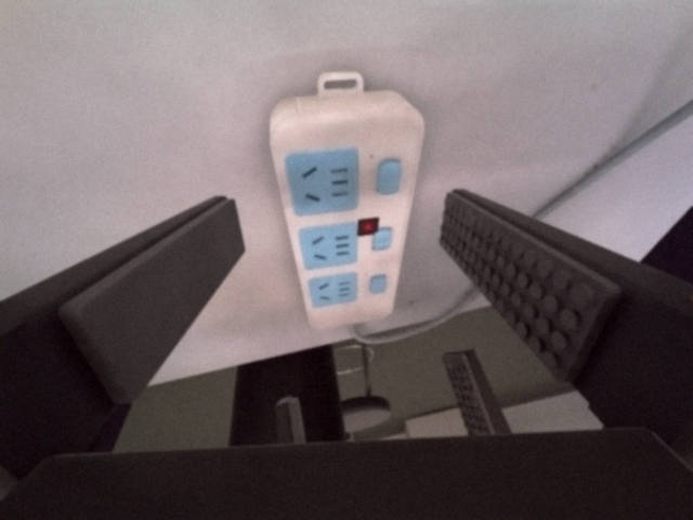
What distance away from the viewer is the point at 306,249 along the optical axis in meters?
0.158

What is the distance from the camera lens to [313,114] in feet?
0.358

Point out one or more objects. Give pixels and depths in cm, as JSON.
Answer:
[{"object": "white power strip", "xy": [343, 203], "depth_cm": 14.0}]

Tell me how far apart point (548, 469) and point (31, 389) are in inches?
2.16

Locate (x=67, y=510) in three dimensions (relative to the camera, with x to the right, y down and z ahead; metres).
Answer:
(-0.018, 0.016, 0.017)

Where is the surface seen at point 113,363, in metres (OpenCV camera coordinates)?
(-0.036, 0.016, 0.041)

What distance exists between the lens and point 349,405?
111.9 cm

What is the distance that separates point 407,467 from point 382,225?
143 millimetres

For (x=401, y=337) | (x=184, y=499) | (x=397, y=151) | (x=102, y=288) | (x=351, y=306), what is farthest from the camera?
(x=401, y=337)

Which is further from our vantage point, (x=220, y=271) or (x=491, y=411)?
(x=491, y=411)

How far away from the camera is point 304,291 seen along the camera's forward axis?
18.6 centimetres

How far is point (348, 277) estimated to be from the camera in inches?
7.19

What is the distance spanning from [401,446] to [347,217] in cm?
13.3

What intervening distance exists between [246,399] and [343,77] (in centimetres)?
37.0

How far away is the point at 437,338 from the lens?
181.9cm

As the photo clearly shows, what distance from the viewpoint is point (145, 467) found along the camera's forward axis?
18 mm

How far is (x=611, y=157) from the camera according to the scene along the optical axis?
0.180 meters

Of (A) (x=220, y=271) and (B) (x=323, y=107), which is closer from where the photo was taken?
(A) (x=220, y=271)
